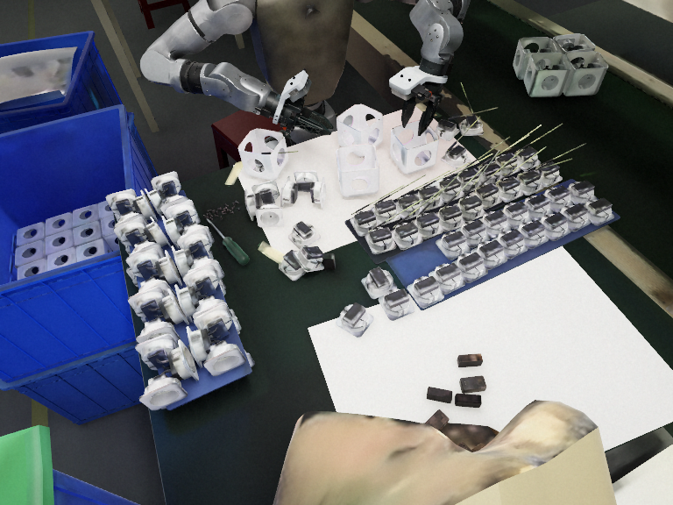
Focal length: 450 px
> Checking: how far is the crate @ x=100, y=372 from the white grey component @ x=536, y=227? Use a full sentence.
The actual distance between the crate @ x=100, y=372 and the white grey component @ x=536, y=227 is close to 118.3 cm.
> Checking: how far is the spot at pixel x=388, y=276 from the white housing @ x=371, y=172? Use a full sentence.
The actual distance between the spot at pixel x=388, y=276 and the white housing @ x=371, y=172 is close to 22.1 cm.
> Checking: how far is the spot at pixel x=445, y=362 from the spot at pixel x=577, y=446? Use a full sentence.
The actual distance between the spot at pixel x=445, y=362 and the spot at pixel x=577, y=446 is close to 31.9 cm.
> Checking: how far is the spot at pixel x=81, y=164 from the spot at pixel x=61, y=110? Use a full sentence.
The actual distance between the spot at pixel x=81, y=164 and the spot at pixel x=61, y=110 is close to 16.4 cm.
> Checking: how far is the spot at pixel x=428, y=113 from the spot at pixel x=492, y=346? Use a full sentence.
The actual distance between the spot at pixel x=428, y=113 and the spot at pixel x=492, y=346 is close to 45.0 cm.
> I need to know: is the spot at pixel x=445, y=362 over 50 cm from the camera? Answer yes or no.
yes
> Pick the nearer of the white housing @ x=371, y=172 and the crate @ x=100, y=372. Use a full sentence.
The nearer to the camera, of the white housing @ x=371, y=172 and the crate @ x=100, y=372, is the white housing.
